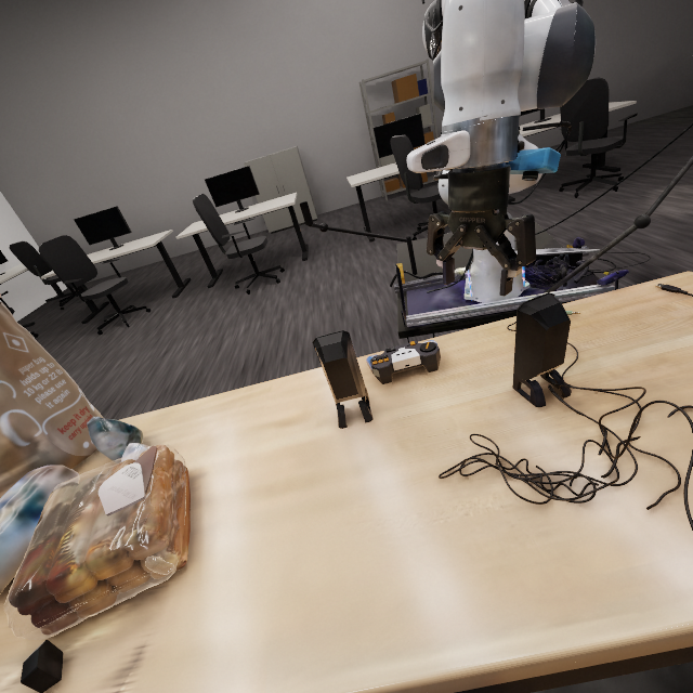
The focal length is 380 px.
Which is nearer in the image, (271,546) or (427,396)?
(271,546)

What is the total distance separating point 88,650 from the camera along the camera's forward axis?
0.47m

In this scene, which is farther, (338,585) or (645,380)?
(645,380)

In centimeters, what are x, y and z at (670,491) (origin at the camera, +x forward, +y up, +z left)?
(43.9, -16.6, -37.2)

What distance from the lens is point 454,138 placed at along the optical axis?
1.424ft

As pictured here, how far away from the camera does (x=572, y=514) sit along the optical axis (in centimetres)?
45.6

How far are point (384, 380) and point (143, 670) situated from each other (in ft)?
1.77

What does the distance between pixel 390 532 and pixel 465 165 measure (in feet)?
1.52

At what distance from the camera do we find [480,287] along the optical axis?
1.11 meters

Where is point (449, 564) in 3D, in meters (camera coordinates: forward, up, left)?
(0.444, -0.253, -0.120)

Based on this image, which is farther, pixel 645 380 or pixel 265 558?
pixel 645 380

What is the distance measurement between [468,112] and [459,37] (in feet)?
0.23

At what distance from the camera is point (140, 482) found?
0.56m

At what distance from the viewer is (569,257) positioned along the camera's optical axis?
1185 millimetres

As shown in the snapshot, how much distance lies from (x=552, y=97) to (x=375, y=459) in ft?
1.79

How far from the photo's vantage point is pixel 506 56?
393 millimetres

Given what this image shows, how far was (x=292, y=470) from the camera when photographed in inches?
24.89
